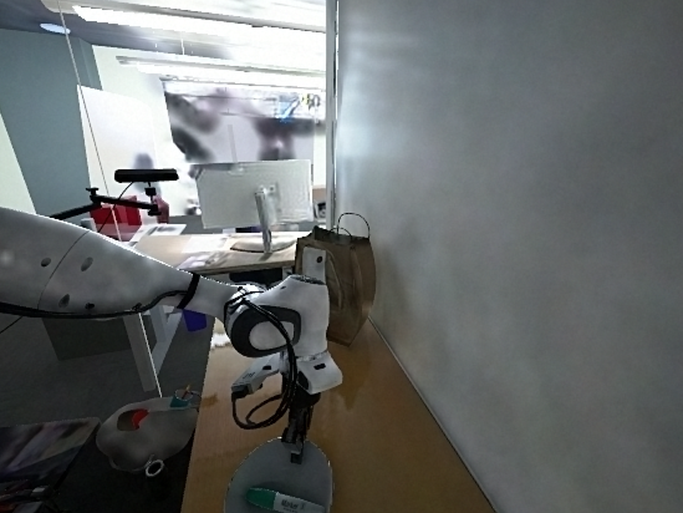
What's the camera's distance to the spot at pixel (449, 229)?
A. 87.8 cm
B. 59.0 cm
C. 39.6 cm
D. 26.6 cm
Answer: B. 59.0 cm
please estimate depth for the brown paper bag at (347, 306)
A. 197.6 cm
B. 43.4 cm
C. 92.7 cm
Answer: C. 92.7 cm
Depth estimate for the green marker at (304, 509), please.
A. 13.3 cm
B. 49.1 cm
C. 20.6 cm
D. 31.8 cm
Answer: B. 49.1 cm
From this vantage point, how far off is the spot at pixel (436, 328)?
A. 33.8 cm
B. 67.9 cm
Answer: B. 67.9 cm
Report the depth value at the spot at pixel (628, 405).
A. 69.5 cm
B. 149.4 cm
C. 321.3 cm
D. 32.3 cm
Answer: D. 32.3 cm
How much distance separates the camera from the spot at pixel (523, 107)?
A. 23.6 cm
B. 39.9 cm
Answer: B. 39.9 cm
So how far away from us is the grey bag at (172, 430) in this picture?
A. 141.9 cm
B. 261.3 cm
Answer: A. 141.9 cm
